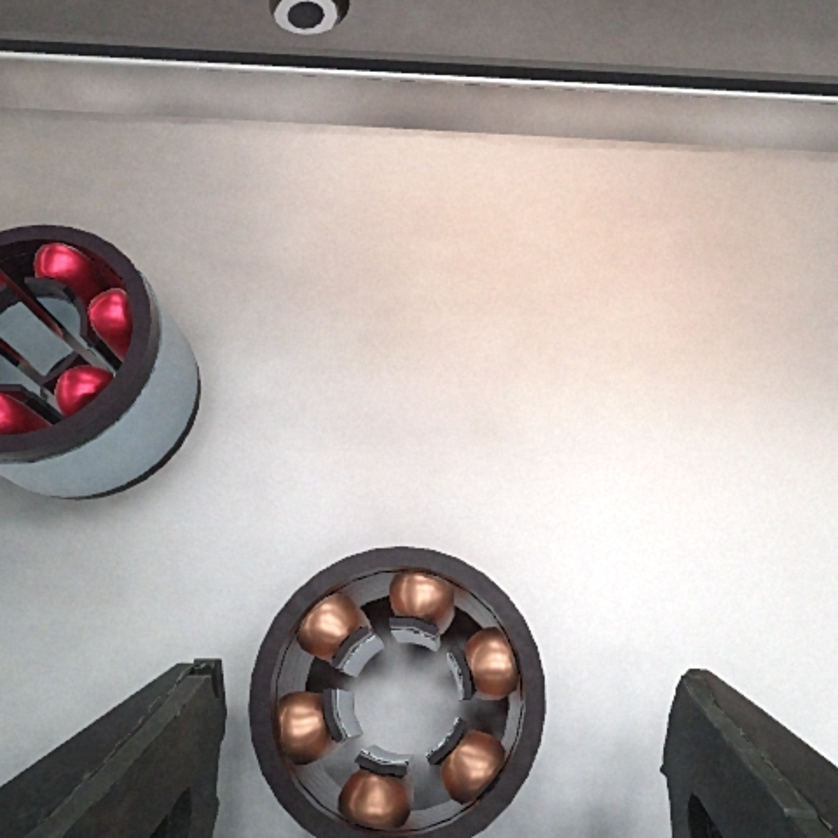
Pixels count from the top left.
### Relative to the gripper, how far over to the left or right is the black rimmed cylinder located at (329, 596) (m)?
left by 0.014 metres

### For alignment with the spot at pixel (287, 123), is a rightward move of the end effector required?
no

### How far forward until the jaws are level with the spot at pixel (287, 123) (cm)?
8.9 centimetres

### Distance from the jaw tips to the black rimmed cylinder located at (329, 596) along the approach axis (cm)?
0.8 centimetres

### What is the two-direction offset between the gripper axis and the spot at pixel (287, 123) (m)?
left by 0.032 metres; up by 0.059 metres

